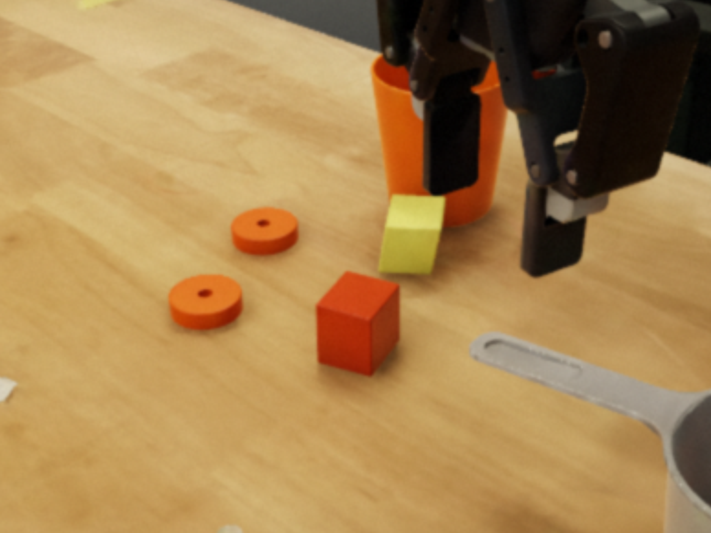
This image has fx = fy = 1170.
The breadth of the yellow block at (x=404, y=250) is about 2.8 cm.
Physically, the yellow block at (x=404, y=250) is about 4.2 cm in length.
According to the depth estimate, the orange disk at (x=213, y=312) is 57.1 cm from the camera.
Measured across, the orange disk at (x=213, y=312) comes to 3.7 cm.
